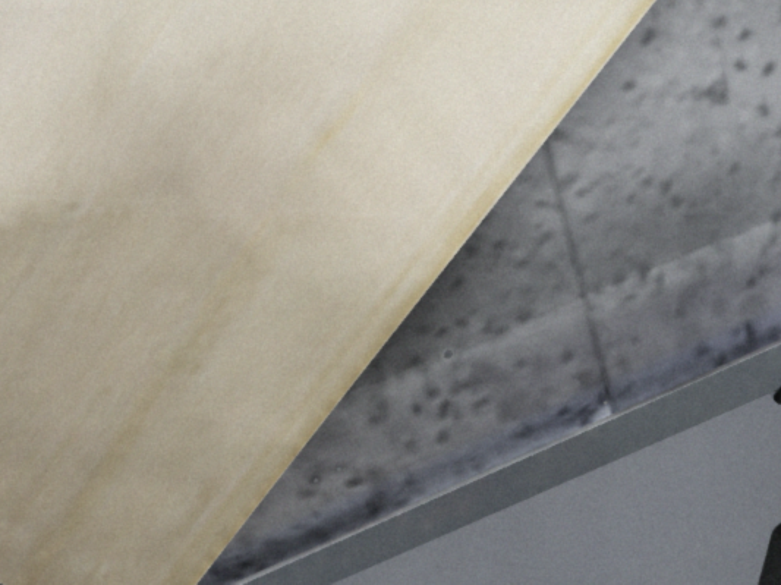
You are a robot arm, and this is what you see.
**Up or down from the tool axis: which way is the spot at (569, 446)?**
down

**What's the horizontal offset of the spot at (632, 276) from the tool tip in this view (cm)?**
right by 3.7

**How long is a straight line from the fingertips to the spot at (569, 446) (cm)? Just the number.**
41.4

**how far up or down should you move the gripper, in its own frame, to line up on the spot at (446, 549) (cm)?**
down by 10.2

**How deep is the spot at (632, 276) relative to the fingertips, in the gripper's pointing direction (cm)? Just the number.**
2.2

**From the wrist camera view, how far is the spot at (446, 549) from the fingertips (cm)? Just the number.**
17.6

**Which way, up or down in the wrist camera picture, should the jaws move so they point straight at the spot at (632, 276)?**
up

